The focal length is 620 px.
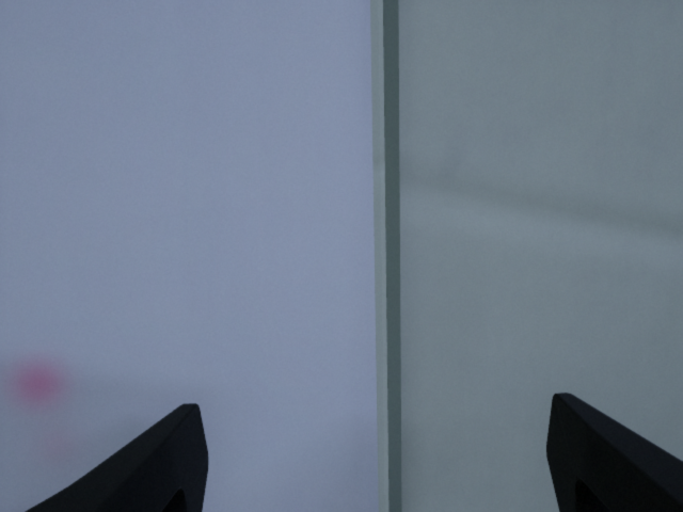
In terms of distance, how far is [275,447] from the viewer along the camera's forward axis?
0.541 feet

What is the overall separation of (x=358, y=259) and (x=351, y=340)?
0.072 feet

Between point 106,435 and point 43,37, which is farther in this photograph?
point 106,435

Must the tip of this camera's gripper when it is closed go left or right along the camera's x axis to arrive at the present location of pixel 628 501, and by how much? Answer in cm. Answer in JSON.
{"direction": "right", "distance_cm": 3.1}

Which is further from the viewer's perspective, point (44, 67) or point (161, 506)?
point (44, 67)

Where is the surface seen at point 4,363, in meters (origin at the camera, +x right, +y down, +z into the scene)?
(-0.077, 0.025, 0.143)

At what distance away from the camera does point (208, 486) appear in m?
0.162

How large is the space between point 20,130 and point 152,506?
88mm

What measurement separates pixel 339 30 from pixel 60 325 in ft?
0.311

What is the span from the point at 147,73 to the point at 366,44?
51 mm

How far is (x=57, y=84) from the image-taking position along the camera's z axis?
0.438 feet

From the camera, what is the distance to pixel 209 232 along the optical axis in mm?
148

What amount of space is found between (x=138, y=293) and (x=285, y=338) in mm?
38

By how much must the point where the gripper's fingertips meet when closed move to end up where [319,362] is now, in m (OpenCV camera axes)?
(-0.012, -0.003, 0.050)

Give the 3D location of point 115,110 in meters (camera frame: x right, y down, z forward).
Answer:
(-0.050, -0.032, 0.138)

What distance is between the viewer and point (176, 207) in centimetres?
14.5

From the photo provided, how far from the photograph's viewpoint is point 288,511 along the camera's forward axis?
6.70 inches

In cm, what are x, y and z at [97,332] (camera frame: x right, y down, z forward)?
(-5.7, 1.8, 14.7)

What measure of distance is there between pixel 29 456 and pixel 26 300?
3.9 cm

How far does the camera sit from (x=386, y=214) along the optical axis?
8.3cm

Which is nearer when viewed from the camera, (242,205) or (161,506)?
(161,506)

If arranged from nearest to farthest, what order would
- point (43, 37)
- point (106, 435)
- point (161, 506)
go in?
point (161, 506) < point (43, 37) < point (106, 435)

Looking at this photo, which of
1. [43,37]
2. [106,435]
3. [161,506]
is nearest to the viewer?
[161,506]

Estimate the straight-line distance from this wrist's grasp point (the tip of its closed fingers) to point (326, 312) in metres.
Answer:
0.051

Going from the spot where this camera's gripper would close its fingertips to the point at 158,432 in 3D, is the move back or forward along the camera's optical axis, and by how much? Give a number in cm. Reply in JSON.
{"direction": "back", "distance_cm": 1.7}

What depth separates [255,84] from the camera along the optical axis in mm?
144

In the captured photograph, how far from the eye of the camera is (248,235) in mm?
151
